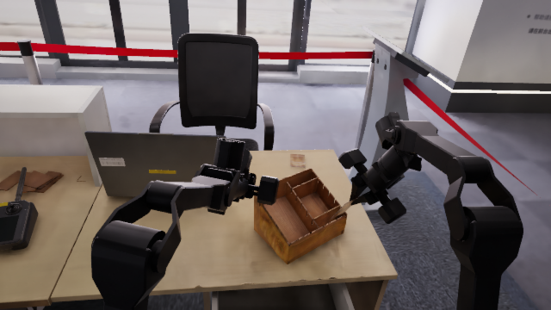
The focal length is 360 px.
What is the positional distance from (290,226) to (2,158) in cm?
101.2

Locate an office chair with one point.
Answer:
(215, 78)

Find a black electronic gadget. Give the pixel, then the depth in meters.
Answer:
(21, 216), 0.914 meters

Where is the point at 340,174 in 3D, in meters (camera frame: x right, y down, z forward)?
(0.226, 0.067, 1.252)

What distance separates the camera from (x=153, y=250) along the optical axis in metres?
0.402

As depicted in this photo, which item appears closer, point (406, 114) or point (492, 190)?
point (492, 190)

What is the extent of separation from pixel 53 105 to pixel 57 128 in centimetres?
21.5

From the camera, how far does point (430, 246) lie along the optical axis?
6.650 feet

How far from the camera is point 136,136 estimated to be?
918 millimetres

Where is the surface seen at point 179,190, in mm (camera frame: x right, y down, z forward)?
(-125, 47, 470)

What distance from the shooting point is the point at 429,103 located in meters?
1.694

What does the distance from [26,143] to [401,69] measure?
1.628m

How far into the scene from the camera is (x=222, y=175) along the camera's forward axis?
685 millimetres

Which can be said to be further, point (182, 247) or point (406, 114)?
point (406, 114)

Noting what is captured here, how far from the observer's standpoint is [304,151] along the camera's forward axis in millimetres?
1373

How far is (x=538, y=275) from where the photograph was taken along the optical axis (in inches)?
74.79

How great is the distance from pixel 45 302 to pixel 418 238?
186.6 cm

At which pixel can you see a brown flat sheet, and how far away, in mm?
(38, 181), 1097 mm

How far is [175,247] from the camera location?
17.29 inches

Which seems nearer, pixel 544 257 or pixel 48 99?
pixel 48 99
